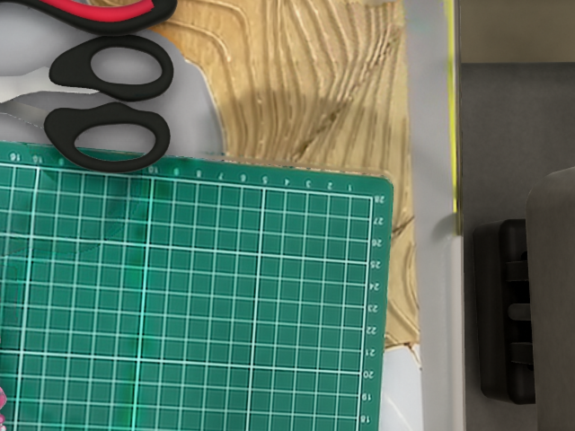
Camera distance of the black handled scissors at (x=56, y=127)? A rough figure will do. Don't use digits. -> Fifty-two centimetres.
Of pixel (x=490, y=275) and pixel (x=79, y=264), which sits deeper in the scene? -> Pixel (x=490, y=275).
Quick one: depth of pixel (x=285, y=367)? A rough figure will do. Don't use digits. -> Fifty-four centimetres.
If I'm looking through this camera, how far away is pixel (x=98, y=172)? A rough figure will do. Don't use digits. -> Fifty-three centimetres.
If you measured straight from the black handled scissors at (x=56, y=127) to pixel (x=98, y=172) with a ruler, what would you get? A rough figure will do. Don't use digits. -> Three centimetres.
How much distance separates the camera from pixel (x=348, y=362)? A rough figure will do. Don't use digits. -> Fifty-five centimetres.
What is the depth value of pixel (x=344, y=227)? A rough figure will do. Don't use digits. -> Fifty-five centimetres.
